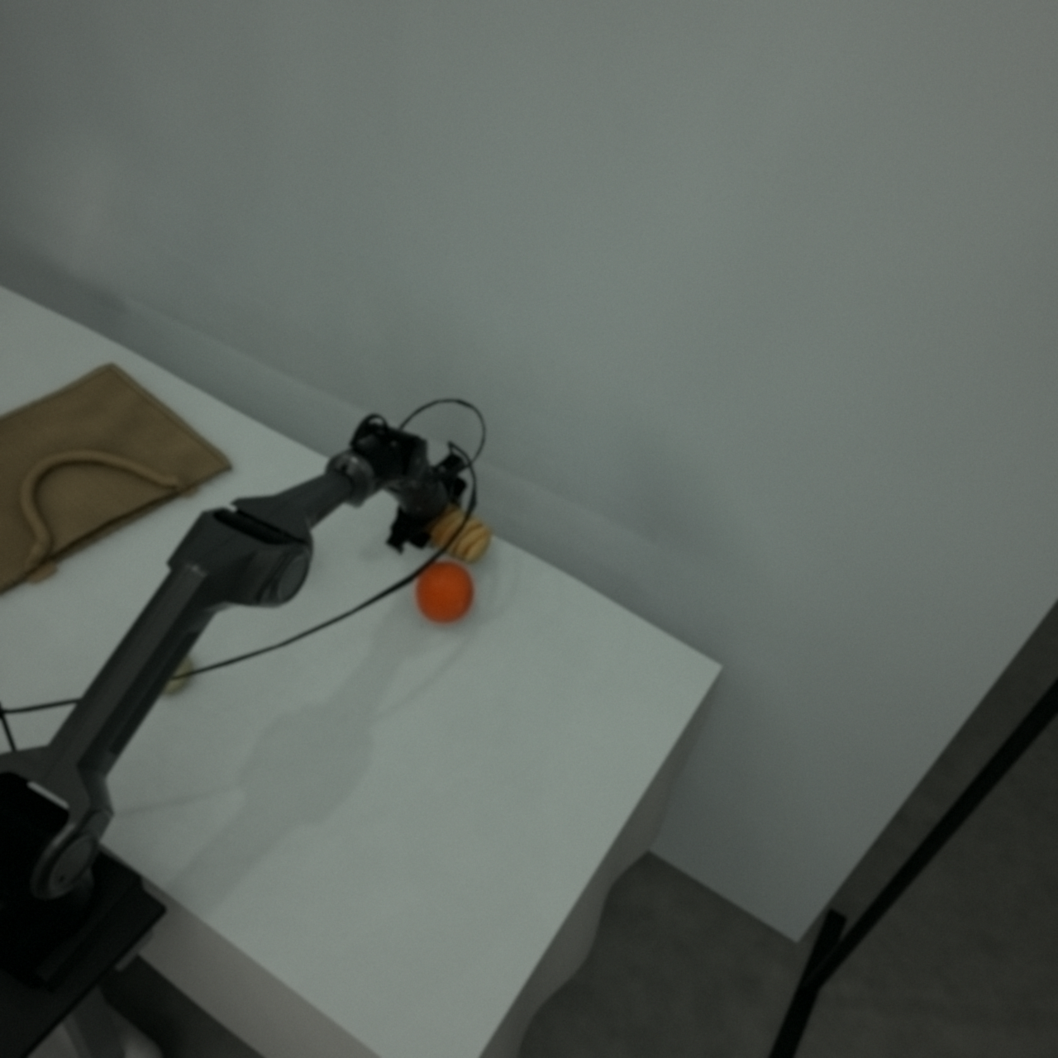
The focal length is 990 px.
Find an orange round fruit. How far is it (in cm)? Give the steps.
Position in the image: (438, 597)
Edge pixels: (444, 561), (444, 624)
Size in the image = 624 - 561 = 63 px
True size: about 7.8 cm
Depth = focal length * true size / size in the image = 990 * 7.8 / 63 = 122.6 cm
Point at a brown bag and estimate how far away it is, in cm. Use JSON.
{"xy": [116, 462], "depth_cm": 133.4}
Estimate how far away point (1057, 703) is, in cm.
114.3
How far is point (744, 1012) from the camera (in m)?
1.73
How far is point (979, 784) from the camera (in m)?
1.27
